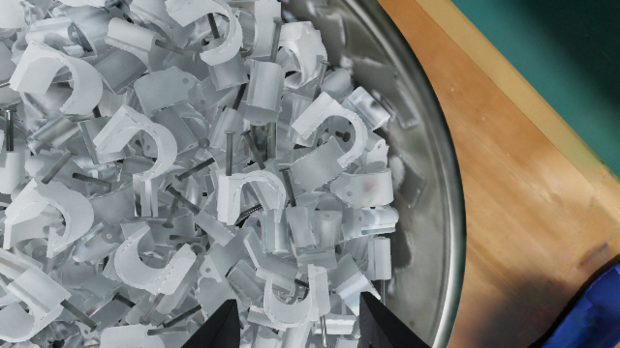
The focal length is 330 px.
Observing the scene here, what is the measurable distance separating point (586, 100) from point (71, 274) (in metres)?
0.378

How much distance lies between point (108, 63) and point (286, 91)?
63mm

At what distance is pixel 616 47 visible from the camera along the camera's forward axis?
0.278 metres

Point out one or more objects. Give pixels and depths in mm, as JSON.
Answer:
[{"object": "white plastic clip", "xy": [301, 311], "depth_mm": 118}]

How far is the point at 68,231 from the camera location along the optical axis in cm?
10.7

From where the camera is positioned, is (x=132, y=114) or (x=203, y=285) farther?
(x=203, y=285)

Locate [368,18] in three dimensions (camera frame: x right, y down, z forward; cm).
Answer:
(1.8, -4.9, 10.4)

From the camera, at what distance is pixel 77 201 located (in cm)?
11.2

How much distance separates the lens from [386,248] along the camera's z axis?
0.129 metres

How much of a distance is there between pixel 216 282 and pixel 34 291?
5.9 cm

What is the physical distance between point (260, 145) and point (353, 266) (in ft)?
0.192

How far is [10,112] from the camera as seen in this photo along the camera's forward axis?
0.376 feet

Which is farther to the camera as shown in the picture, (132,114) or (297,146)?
(297,146)

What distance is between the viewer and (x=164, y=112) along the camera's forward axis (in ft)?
0.381

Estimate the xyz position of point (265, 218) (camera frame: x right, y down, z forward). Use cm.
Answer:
(-1.7, 1.7, 12.8)

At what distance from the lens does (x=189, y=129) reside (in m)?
0.124

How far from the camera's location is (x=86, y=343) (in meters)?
0.155
